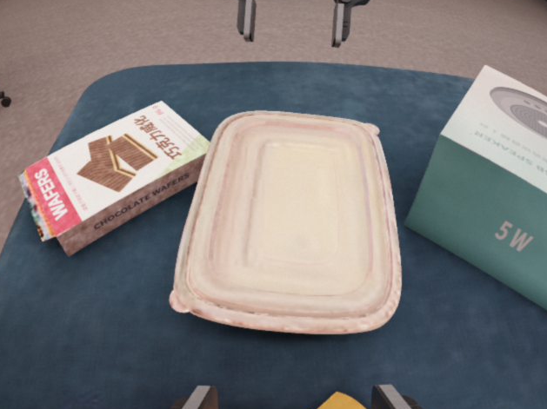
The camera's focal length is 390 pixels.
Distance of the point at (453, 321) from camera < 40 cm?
Yep.
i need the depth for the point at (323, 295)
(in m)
It's 0.203 m away.
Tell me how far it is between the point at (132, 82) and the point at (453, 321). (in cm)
I get 44.2 cm.
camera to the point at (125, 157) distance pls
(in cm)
That's 32.0 cm.
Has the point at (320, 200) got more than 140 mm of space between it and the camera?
Yep.
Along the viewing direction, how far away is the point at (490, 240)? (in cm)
Around 26.1 cm.
